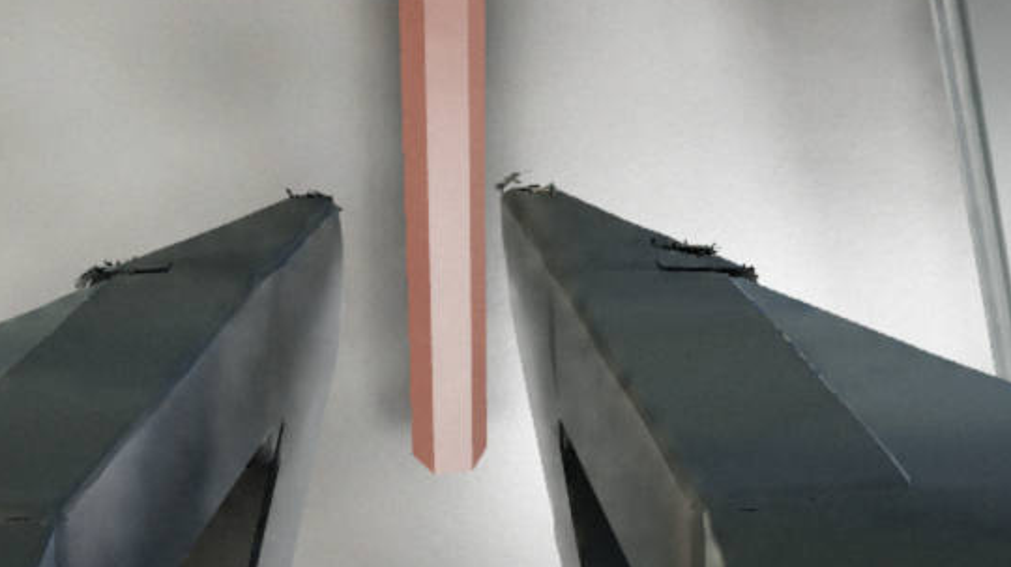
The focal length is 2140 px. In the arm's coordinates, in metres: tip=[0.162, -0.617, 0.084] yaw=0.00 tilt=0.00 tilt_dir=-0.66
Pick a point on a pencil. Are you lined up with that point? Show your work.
Pencil: pixel (446, 307)
Spot straight below the gripper: (425, 89)
Gap right in the picture ≈ 0.001 m
Gap up in the picture ≈ -0.023 m
Picture right, in the arm's axes = (cos(yaw), sin(yaw)) = (cos(0.00), sin(0.00)) = (1.000, 0.000)
Picture up, in the arm's axes = (-sin(yaw), cos(yaw)) = (0.000, 1.000)
Move = gap right × picture right + gap up × picture up = 0.001 × (1.000, 0.000) + (-0.023) × (0.000, 1.000) = (0.001, -0.023) m
Target = tip + move = (0.162, -0.617) + (0.001, -0.023) = (0.163, -0.640) m
Distance to move = √(0.001² + (-0.023)²) = 0.023 m
Lined up (within 0.02 m)? 0.023 ≥ 0.02, so no
